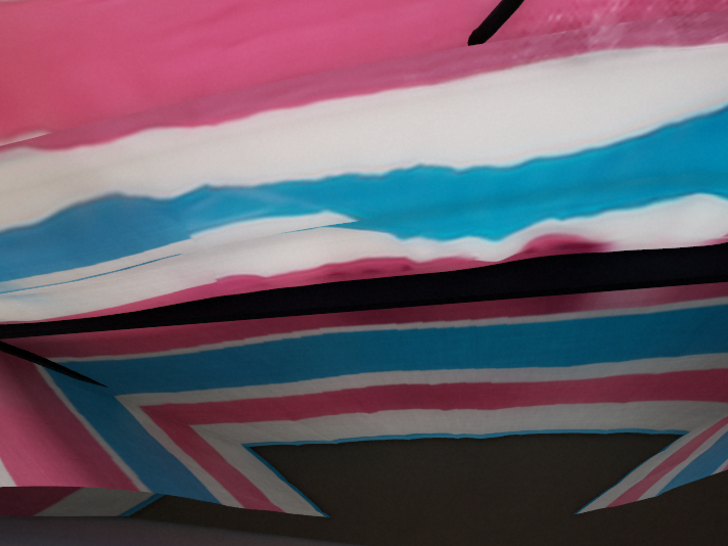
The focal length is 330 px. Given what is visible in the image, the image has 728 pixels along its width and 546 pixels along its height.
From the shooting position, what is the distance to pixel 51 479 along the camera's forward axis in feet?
1.160

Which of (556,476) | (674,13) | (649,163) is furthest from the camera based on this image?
(556,476)

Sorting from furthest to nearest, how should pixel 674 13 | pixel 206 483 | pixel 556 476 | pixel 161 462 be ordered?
pixel 556 476 → pixel 206 483 → pixel 161 462 → pixel 674 13

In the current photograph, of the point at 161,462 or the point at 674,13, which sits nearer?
the point at 674,13

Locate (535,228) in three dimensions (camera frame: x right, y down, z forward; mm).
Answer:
(169, -43, 301)

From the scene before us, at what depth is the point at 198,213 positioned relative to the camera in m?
0.322

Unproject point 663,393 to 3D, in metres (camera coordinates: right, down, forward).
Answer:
(0.577, 0.232, 0.546)

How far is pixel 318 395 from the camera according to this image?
25.82 inches

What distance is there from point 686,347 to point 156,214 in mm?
676

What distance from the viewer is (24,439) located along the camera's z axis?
1.300 feet

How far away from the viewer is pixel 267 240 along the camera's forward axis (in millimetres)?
326

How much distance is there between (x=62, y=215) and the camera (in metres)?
0.316

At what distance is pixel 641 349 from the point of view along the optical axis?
431 millimetres

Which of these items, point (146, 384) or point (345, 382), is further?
point (146, 384)

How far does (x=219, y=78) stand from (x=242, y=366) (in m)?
0.440

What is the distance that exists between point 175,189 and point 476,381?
1.681ft

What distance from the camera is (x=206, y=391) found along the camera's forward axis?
66.5 centimetres

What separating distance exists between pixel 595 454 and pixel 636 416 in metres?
0.183

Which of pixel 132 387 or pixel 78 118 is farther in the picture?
pixel 132 387

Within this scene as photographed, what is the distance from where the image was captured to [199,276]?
38.6cm

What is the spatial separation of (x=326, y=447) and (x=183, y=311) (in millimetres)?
748

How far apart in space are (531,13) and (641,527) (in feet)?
3.392

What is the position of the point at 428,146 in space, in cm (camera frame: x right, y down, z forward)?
(5.6, -10.1, 26.5)
